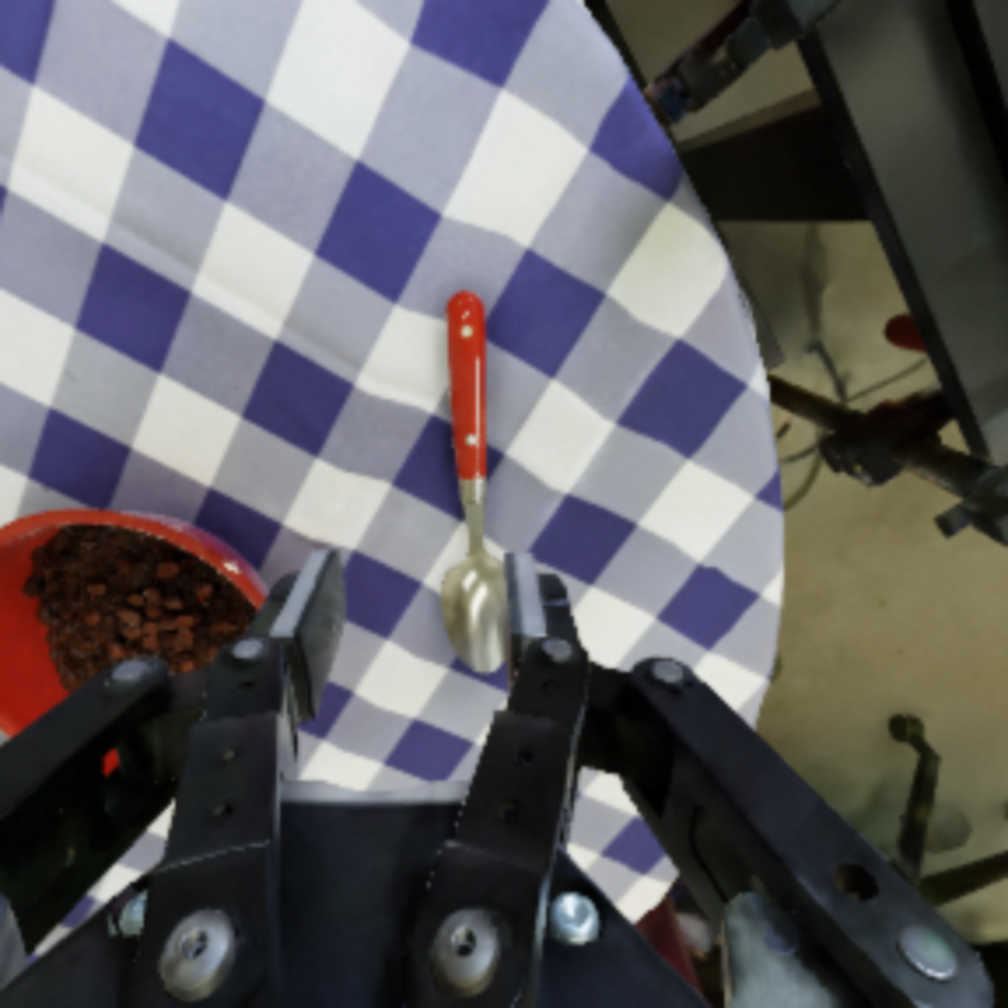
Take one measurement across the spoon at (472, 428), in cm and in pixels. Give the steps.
Actual size ~ 19.2 cm
Edge pixels: (472, 294), (472, 671)
Size in the image = 671 - 294 = 377 px
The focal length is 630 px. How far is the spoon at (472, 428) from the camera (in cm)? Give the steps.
Depth = focal length * actual size / size in the image = 630 * 19.2 / 377 = 32.1 cm
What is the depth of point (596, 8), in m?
0.777
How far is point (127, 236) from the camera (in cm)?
27.4
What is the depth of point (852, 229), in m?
0.953
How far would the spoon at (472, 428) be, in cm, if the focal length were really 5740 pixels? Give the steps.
Depth = focal length * actual size / size in the image = 5740 * 19.2 / 377 = 292.3 cm
